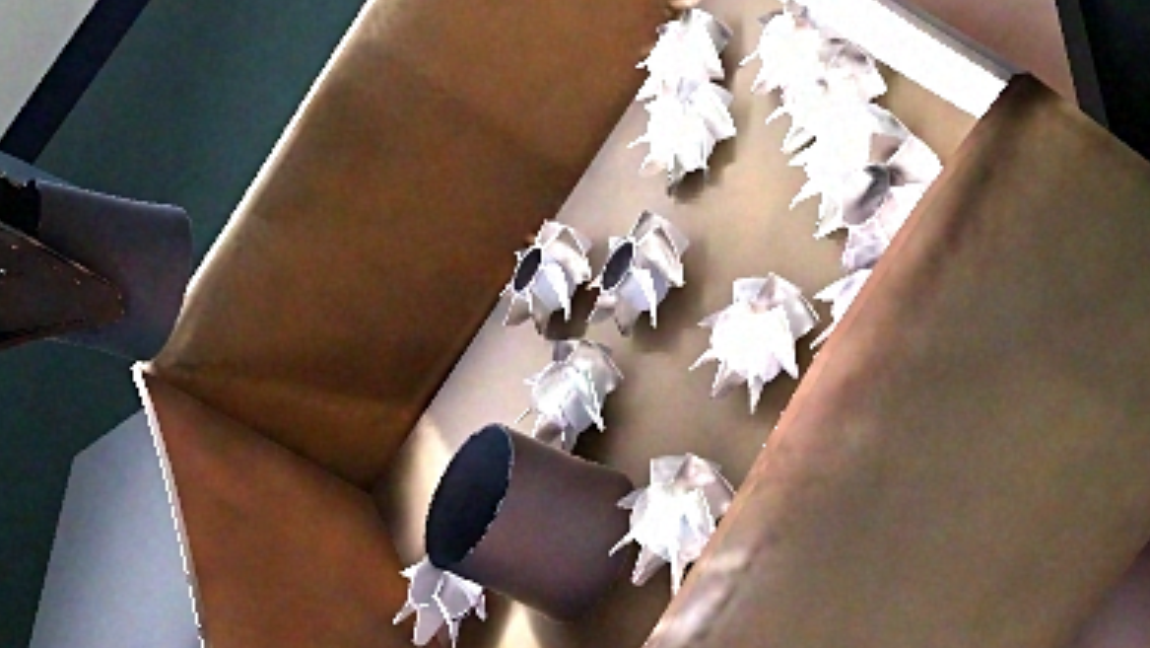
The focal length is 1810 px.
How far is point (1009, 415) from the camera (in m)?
0.411
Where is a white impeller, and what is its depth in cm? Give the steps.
Position in the image: (672, 128)
Endpoints: (660, 171), (713, 83)
Size in the image = √((713 − 660)² + (171 − 83)²) = 103 px
Physical size ≈ 4.1 cm
Distance from the camera = focal length × physical size ÷ size in the image = 1810 × 4.1 ÷ 103 = 72.0 cm
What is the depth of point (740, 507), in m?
0.385
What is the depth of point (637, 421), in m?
0.649
